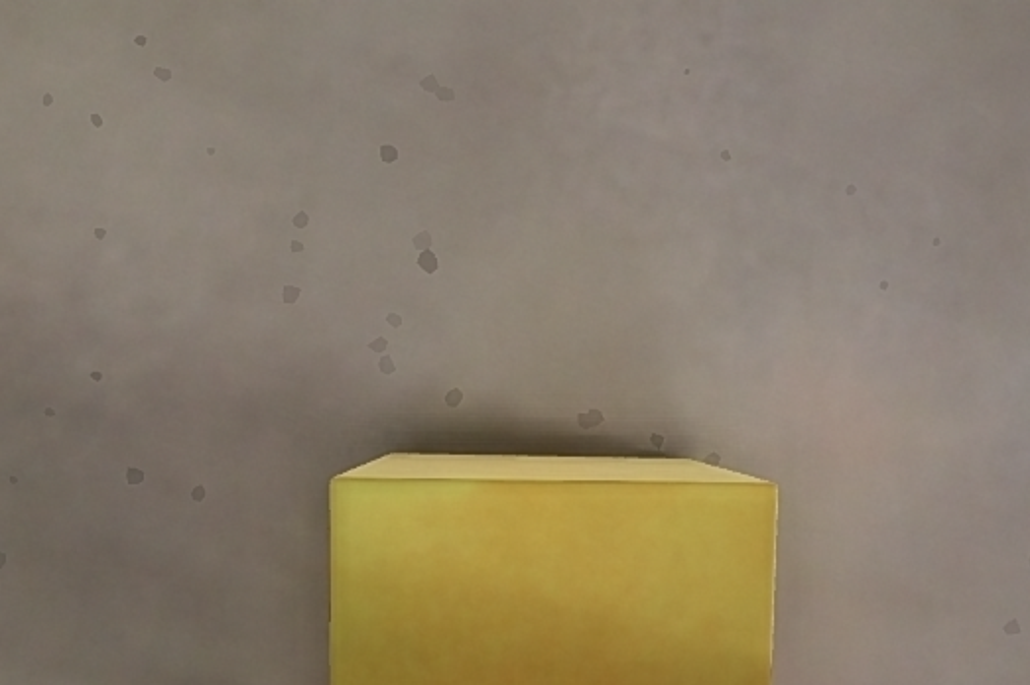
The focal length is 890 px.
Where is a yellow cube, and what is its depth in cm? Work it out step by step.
Location: (485, 676)
Opposite edges: (330, 684), (771, 684)
Size in pixels = 771 − 330 = 441 px
Real size ≈ 6.0 cm
Depth = focal length × real size ÷ size in pixels = 890 × 6.0 ÷ 441 = 12.1 cm
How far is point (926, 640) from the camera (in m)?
0.188
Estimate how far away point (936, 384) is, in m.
0.185
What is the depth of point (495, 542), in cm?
12.0
